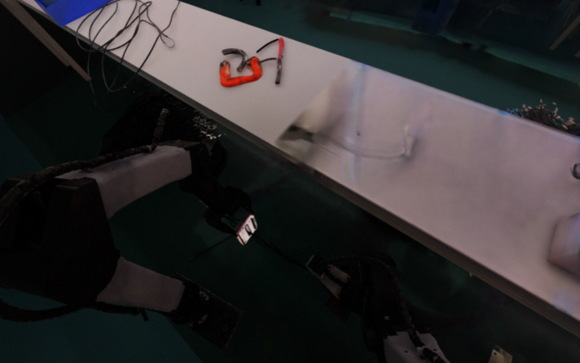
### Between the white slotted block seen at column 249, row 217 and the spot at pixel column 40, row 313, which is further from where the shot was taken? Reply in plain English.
That would be the white slotted block seen at column 249, row 217.

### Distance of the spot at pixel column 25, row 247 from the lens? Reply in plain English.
It's roughly 8.9 in from the lens.

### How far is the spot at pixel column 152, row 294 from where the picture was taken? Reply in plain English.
I'd estimate 14.3 in.

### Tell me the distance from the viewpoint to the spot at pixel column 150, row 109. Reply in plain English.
It's 32.5 in away.

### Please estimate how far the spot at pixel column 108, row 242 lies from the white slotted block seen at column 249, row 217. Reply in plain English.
14.3 in

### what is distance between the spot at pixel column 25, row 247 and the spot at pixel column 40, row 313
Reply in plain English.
approx 2.6 in

